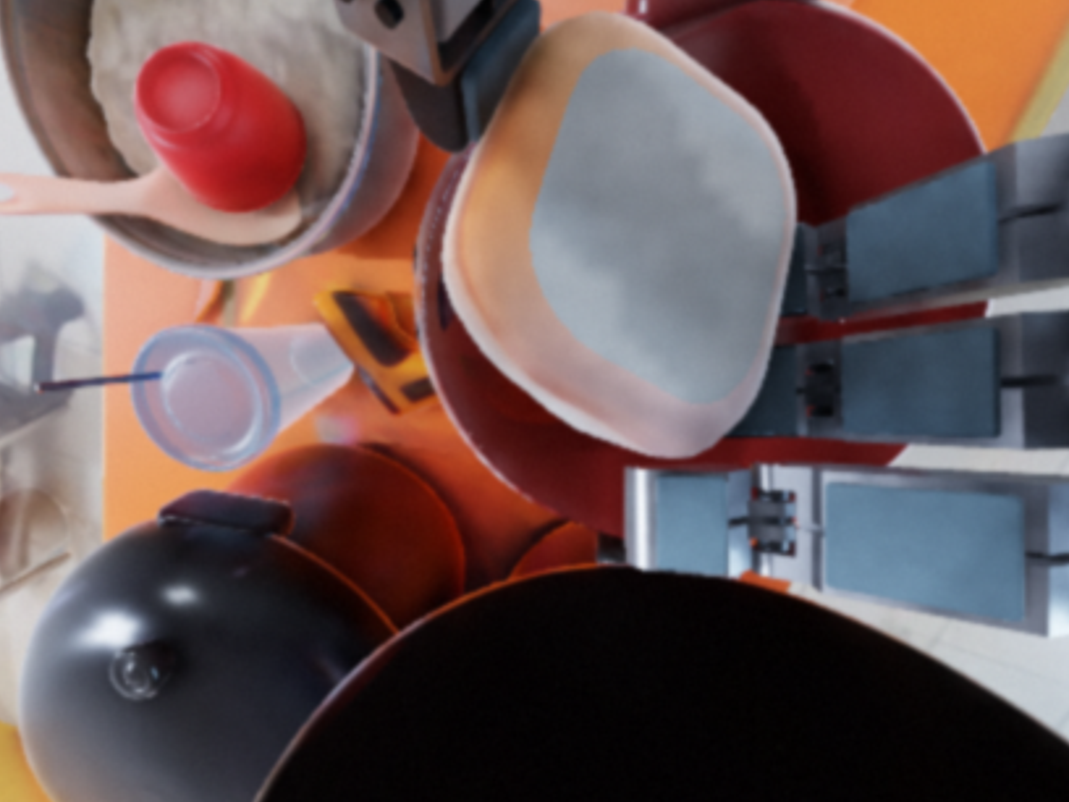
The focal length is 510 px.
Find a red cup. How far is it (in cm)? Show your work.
Position in the image: (221, 108)
Edges: (169, 172), (265, 76)
Apparent size = sqrt((265 - 169)^2 + (172 - 76)^2) = 136 px
Physical size: about 7.9 cm
Depth = focal length * physical size / apparent size = 510 * 7.9 / 136 = 29.6 cm
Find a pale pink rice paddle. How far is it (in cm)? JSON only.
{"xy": [77, 195], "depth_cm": 32.3}
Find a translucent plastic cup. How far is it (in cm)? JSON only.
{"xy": [315, 368], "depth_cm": 39.1}
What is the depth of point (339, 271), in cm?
44.6
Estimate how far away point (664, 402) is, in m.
0.10
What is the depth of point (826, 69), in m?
0.23
